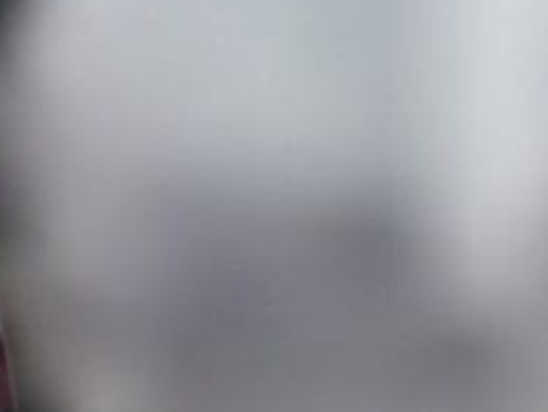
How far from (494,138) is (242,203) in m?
0.02

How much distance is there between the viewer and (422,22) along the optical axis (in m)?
0.08

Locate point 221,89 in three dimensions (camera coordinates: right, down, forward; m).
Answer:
(-0.004, -0.010, 0.083)

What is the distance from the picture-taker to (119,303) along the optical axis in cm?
9.2

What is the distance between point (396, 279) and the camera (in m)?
0.09

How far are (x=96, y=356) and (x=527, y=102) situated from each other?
0.05 meters

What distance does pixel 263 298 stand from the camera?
0.09 meters

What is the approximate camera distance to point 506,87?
0.261ft

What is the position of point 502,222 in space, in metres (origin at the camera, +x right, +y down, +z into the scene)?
(0.021, 0.002, 0.083)

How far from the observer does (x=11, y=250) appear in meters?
0.09

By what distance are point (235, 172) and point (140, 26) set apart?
0.01 metres

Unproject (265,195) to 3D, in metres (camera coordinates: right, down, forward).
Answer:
(-0.001, -0.001, 0.086)

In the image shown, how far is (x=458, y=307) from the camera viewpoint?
0.09 meters

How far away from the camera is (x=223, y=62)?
8.3cm

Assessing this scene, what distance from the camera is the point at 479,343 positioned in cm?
8.8
